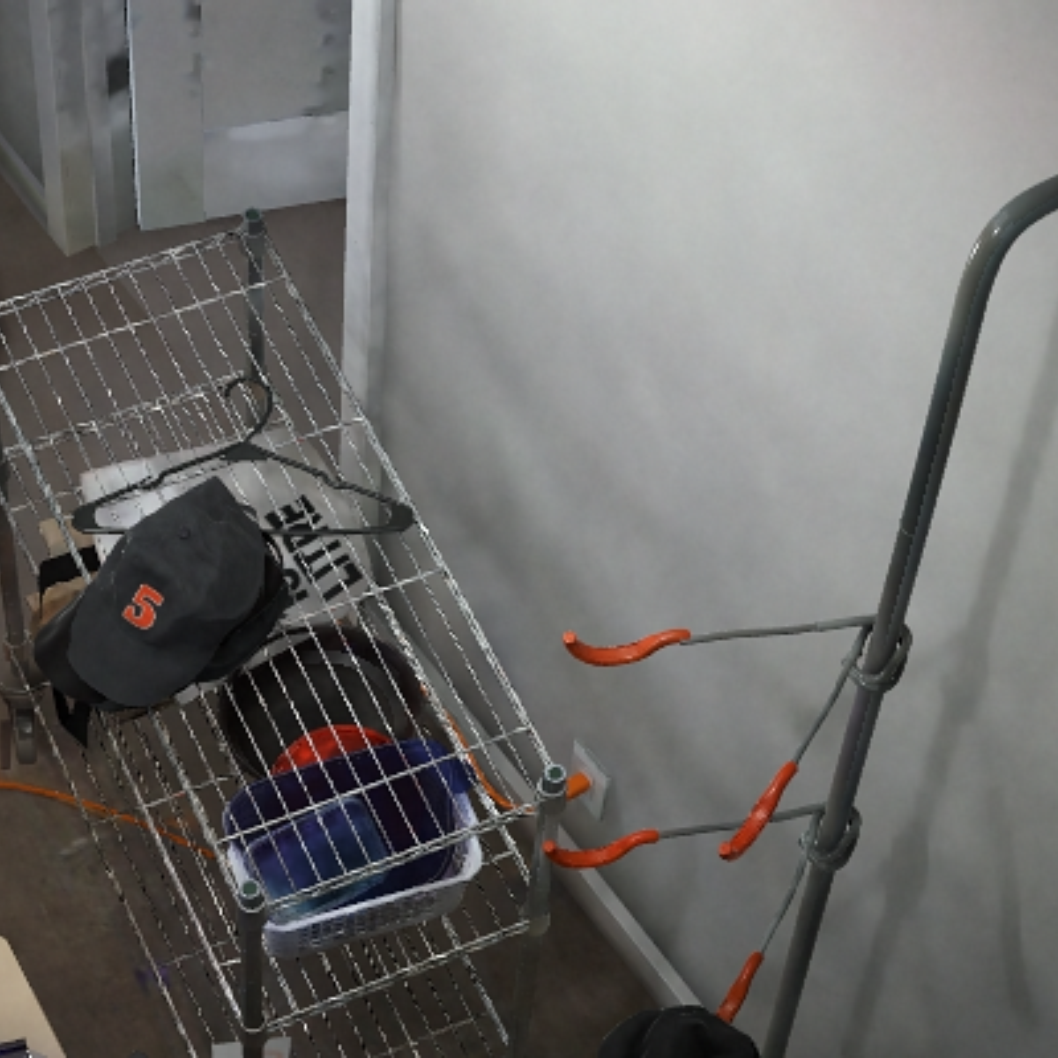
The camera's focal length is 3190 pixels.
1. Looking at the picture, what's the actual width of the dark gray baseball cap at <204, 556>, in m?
Around 0.17 m across.
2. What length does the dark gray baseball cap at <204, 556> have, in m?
About 0.27 m, I think.
